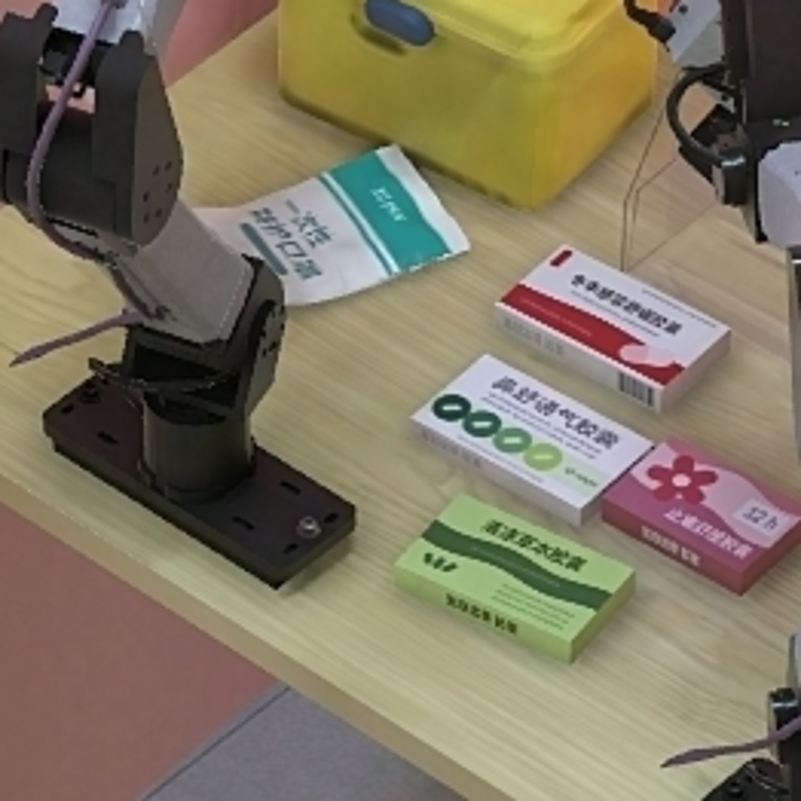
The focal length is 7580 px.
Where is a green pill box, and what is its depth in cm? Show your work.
Position in the image: (490, 554)
Edges: (419, 535), (609, 620)
Size in the image = sqrt((609 - 419)^2 + (620 - 535)^2) = 208 px
Physical size: about 12.5 cm
Depth = focal length * physical size / size in the image = 7580 * 12.5 / 208 = 455.5 cm
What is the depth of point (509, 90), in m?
4.63
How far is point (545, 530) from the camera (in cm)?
443.0
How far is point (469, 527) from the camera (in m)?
4.43
